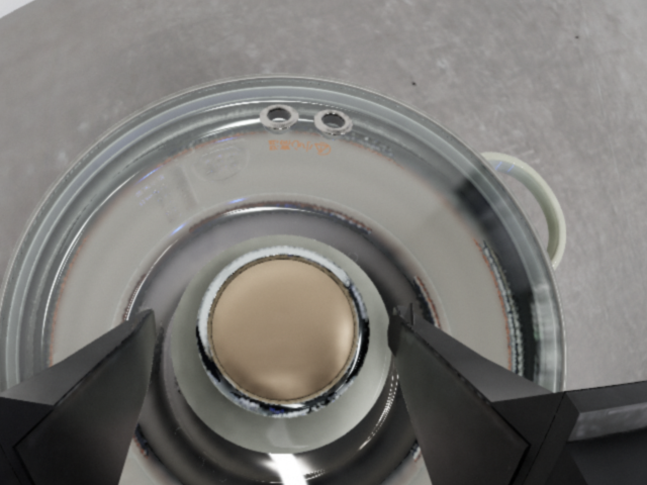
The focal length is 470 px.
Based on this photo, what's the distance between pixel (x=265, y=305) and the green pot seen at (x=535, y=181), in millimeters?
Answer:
165 mm.
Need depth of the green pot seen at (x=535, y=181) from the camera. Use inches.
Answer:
8.6 in.
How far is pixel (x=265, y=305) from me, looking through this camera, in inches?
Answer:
4.6 in.
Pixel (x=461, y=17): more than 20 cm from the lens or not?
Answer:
Yes.
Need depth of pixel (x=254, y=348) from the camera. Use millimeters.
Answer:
113 mm.
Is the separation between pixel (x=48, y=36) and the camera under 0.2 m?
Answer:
No.
